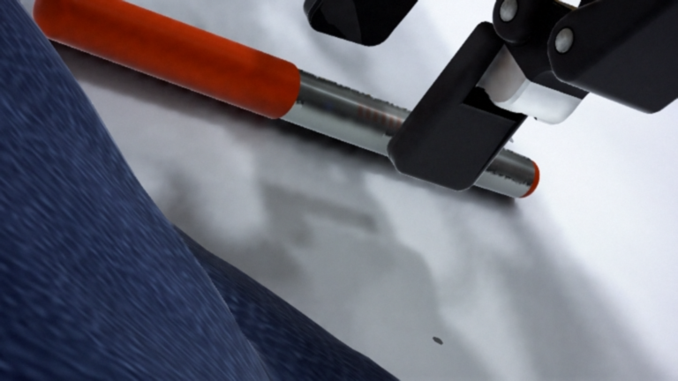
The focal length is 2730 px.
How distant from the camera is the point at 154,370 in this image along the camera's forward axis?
1.162ft

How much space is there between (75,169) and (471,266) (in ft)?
0.66

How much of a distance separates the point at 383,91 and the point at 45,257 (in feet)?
0.93

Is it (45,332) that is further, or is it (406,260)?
(406,260)

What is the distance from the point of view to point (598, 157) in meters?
0.69

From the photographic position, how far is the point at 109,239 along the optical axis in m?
0.39

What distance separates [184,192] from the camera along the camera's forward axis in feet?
1.77

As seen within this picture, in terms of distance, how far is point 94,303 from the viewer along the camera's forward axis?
36.1 cm

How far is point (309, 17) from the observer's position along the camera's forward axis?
600 mm

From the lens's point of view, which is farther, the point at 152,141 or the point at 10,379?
the point at 152,141

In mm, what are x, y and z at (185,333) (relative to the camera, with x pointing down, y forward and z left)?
(20, 386, 22)

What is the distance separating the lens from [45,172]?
15.37 inches

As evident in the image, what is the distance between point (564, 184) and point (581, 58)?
5.31 inches

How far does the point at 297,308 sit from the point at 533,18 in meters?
0.07

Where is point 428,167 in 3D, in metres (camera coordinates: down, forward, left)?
(-0.005, 0.570, -0.019)

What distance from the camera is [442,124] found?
22.16 inches

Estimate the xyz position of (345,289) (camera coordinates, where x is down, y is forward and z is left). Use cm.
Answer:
(2.0, 54.9, -0.1)

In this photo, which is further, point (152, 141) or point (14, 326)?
point (152, 141)

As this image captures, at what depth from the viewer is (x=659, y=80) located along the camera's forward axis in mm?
535

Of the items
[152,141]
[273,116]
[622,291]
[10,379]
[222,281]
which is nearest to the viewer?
[10,379]

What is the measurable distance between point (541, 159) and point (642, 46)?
14.2cm

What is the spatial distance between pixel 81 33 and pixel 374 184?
0.08m

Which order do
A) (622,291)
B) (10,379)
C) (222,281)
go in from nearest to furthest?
(10,379)
(222,281)
(622,291)
